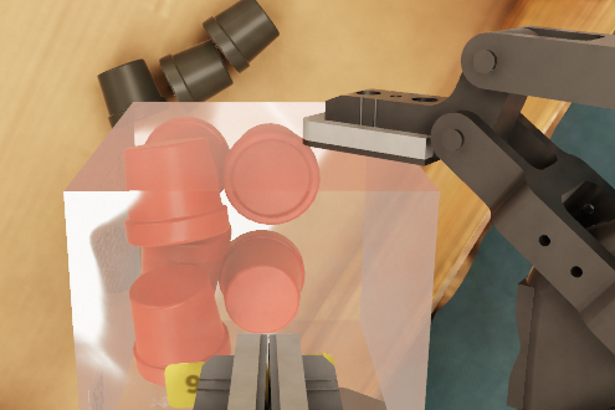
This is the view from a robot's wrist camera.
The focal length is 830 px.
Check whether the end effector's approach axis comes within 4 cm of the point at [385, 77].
no
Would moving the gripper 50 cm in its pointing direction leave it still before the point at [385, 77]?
no
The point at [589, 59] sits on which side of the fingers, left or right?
right
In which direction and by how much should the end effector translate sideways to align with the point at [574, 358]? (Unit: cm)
right 6.7 cm
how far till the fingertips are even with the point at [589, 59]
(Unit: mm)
7 mm
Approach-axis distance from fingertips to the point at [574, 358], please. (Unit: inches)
0.2 in
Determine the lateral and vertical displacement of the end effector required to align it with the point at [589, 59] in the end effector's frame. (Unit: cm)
right 6.4 cm; up 6.9 cm
